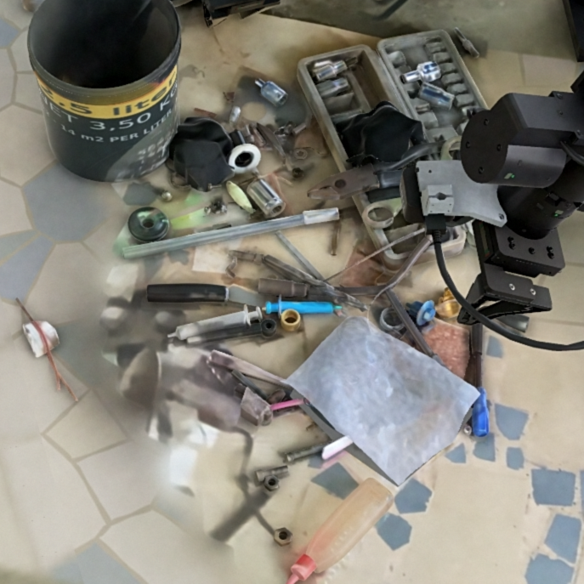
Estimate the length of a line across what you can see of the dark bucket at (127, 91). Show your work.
True span: about 15.8 cm
Edges: (35, 78), (178, 78)
Span in pixels = 178 - 35 = 143 px
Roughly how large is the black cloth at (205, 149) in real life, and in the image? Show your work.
True span: about 7.3 cm
Edges: (174, 168), (229, 136)
Span in pixels = sqrt((229 - 174)^2 + (168 - 136)^2) = 64 px
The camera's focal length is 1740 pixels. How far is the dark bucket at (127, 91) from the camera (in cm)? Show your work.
Depth = focal length * true span / span in pixels = 1740 * 15.8 / 143 = 192.3 cm
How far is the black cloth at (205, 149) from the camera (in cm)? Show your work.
Depth = focal length * true span / span in pixels = 1740 * 7.3 / 64 = 198.5 cm
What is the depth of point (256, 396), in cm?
178.2
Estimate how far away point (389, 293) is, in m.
1.841
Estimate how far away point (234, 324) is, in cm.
184.5
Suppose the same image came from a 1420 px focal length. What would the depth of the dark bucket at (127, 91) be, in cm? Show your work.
Depth = focal length * true span / span in pixels = 1420 * 15.8 / 143 = 156.9 cm
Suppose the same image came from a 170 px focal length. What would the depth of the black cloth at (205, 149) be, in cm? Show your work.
Depth = focal length * true span / span in pixels = 170 * 7.3 / 64 = 19.4 cm
